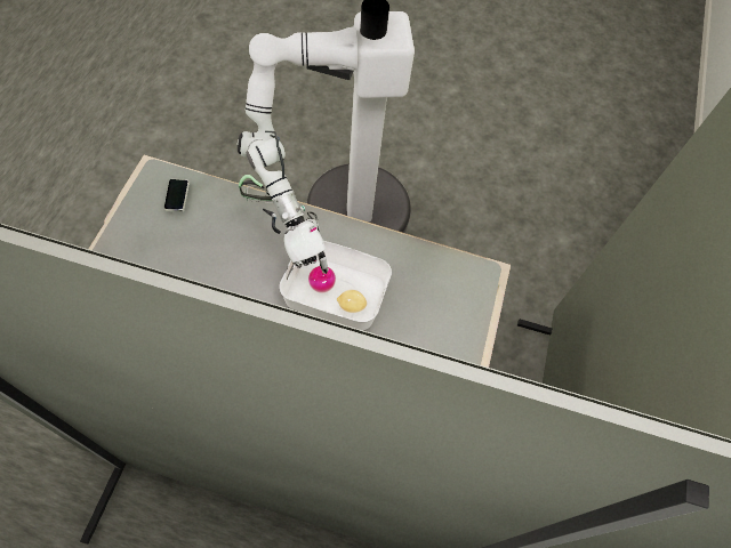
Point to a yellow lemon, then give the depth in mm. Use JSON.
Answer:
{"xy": [347, 298], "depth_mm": 1720}

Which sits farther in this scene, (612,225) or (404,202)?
(612,225)

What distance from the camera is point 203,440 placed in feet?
4.40

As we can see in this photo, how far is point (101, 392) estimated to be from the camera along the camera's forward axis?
3.954 feet

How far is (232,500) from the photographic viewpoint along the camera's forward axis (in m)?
2.25

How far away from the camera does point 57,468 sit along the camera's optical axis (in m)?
2.27

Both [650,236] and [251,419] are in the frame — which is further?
[650,236]

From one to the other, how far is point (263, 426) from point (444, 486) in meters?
0.32

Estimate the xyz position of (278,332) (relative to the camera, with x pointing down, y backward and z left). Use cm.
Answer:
(6.1, -63.9, 9.0)

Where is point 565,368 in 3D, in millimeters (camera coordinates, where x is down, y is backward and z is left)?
(343, -2250, -729)

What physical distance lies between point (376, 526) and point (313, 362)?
1251 millimetres

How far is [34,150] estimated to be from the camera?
2922 mm

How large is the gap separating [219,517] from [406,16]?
178.1cm

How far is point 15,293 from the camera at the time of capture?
793mm

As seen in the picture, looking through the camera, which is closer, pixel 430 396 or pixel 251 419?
pixel 430 396

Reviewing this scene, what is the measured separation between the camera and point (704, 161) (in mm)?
1554

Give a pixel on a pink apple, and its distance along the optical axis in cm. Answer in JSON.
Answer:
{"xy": [320, 280], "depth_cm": 173.2}

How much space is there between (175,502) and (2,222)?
4.867 feet

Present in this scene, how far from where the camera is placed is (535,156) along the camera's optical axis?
10.122ft
